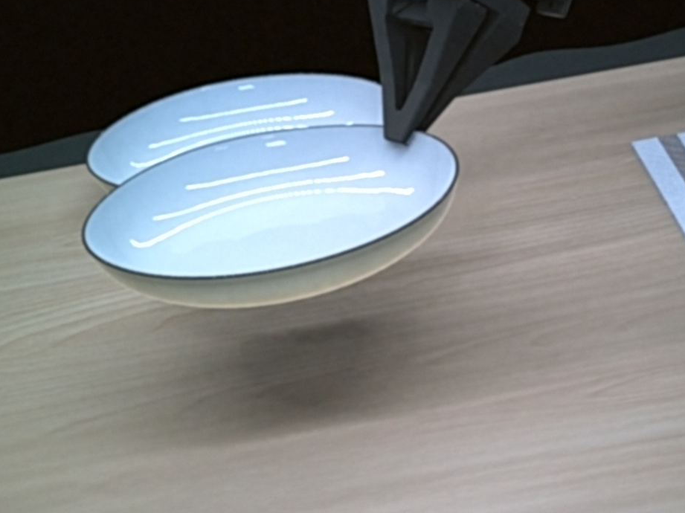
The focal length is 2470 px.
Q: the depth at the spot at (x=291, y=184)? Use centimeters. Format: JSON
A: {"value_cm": 123}
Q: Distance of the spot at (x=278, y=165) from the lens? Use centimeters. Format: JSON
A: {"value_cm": 124}
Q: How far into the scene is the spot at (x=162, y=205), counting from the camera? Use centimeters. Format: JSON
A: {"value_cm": 122}
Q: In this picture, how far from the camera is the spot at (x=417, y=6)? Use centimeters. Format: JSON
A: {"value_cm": 121}
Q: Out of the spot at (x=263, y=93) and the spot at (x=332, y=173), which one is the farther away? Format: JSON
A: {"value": "spot at (x=263, y=93)"}
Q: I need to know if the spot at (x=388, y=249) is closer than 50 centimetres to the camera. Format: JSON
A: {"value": false}
